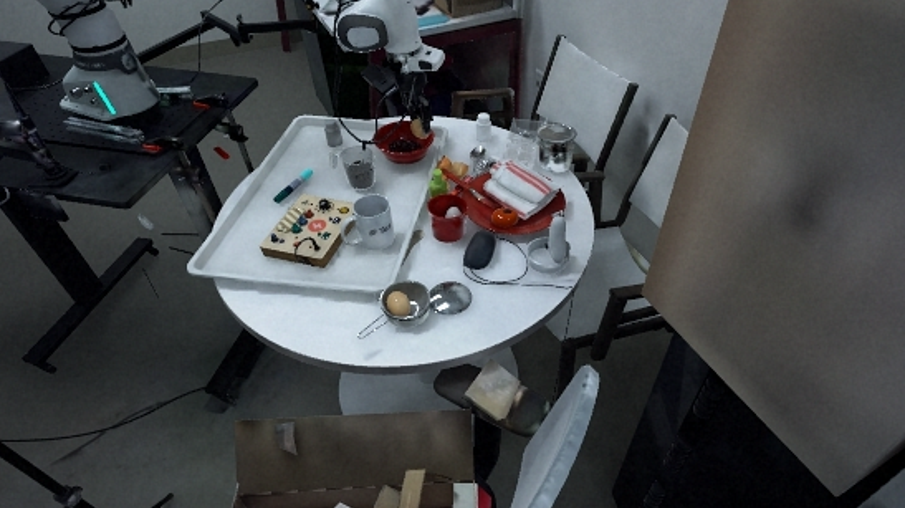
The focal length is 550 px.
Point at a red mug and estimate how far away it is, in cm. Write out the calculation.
Position in the image: (440, 232)
Edge pixels: (446, 193), (446, 242)
Apparent span = 242 − 193 = 49 px
Actual span ≈ 11.6 cm
Depth = focal length × actual span ÷ apparent span = 550 × 11.6 ÷ 49 = 130.2 cm
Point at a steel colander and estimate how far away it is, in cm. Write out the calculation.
Position in the image: (411, 288)
Edge pixels: (385, 312), (426, 287)
Apparent span = √((426 − 385)² + (312 − 287)²) = 48 px
Actual span ≈ 9.6 cm
Depth = focal length × actual span ÷ apparent span = 550 × 9.6 ÷ 48 = 110.0 cm
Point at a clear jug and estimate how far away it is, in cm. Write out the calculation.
Position in the image: (366, 156)
Edge pixels: (352, 147), (352, 188)
Apparent span = 188 − 147 = 41 px
Actual span ≈ 10.5 cm
Depth = focal length × actual span ÷ apparent span = 550 × 10.5 ÷ 41 = 140.9 cm
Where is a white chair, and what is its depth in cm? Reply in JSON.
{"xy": [598, 119], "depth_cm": 194.0}
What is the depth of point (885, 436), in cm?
58.6
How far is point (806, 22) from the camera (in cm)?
51.5
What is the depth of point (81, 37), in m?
1.211
